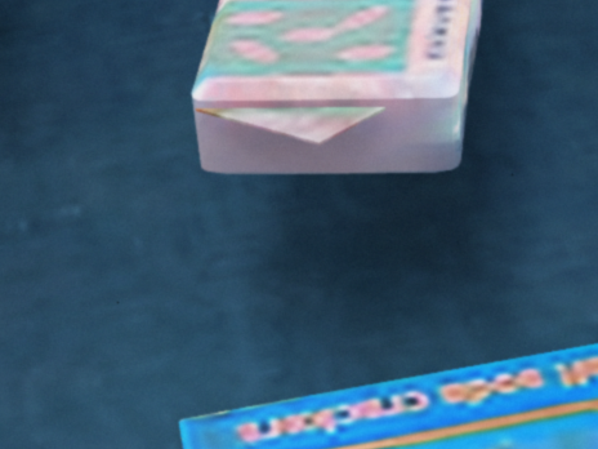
1. Give me the range from the camera to the spot at (120,444).
703 mm
2. Which of the spot at (460,7) and the spot at (16,149) is at the front, depth-wise?
The spot at (460,7)
3. If you measured straight from the spot at (59,225) to the spot at (16,149) with a ruler, what would you get?
52 mm
